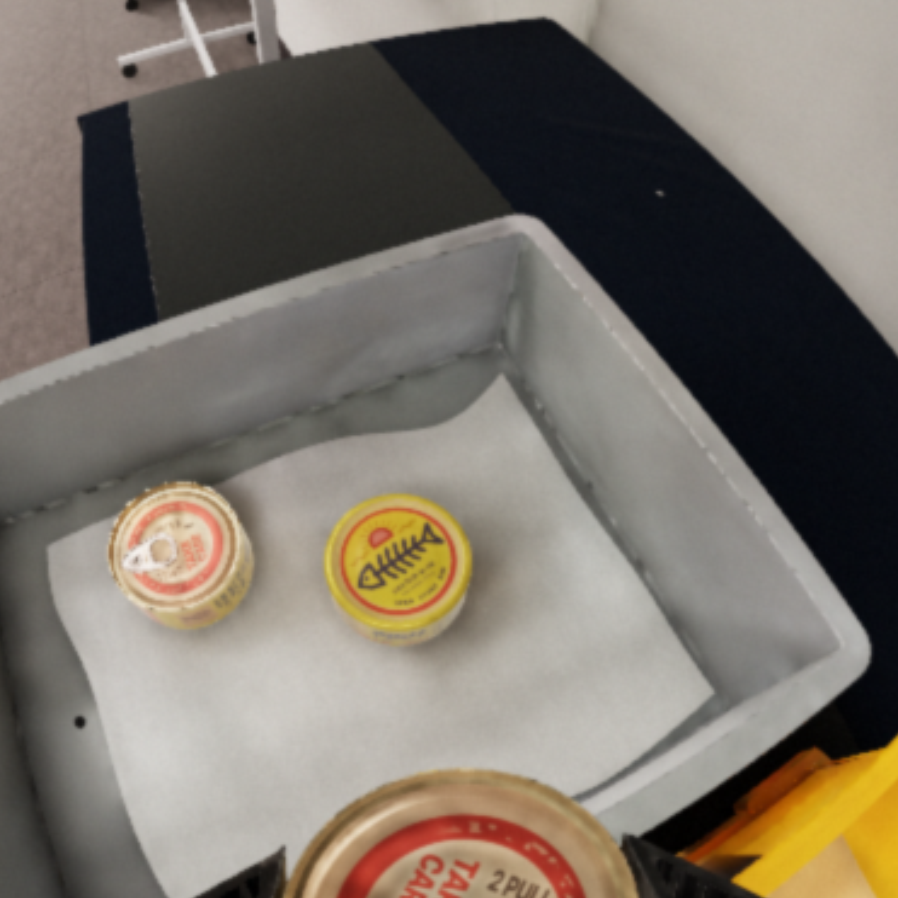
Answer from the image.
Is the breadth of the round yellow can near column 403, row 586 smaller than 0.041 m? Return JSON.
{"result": false}
